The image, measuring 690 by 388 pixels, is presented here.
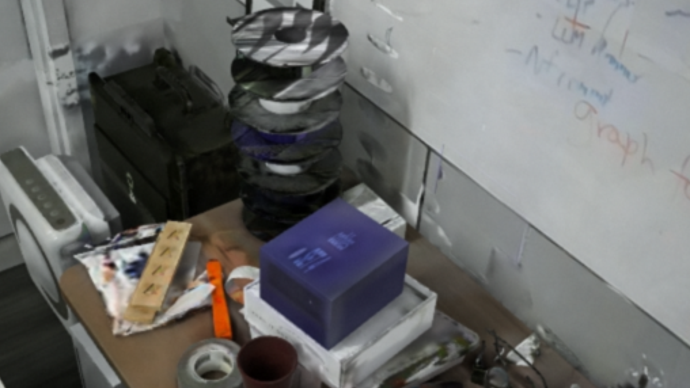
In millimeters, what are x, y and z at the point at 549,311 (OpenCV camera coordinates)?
(353, 203, 1476)

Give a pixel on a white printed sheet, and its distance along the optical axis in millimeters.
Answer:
[121,284], 1537 millimeters

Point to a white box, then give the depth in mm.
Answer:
(342, 360), 1252 mm

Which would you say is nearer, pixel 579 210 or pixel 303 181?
pixel 579 210

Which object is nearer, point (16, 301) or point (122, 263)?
point (122, 263)

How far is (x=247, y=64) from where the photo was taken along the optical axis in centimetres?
149.3

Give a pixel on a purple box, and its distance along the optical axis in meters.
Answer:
(302, 278), 1.227 meters

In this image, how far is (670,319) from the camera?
125.6 cm

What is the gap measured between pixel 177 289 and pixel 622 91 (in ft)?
2.727

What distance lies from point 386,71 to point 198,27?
78.8cm

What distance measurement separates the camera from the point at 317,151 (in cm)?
153.7

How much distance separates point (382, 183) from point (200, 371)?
1.916ft

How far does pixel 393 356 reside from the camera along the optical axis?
1.356 m

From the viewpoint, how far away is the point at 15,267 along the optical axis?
2621 mm

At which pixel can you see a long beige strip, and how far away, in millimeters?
(158, 270), 1515 millimeters

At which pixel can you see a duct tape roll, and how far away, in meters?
(207,360), 1.383 meters

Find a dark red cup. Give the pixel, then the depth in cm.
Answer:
(260, 360), 131.2 cm

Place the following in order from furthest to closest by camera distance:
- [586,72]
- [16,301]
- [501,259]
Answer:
[16,301]
[501,259]
[586,72]

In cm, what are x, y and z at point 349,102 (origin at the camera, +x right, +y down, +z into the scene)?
(1.0, -18.8, 176.2)

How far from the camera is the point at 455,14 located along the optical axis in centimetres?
140.4

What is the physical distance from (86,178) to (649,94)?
159.8 centimetres

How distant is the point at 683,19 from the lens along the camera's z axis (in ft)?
3.497

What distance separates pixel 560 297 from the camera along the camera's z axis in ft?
4.726
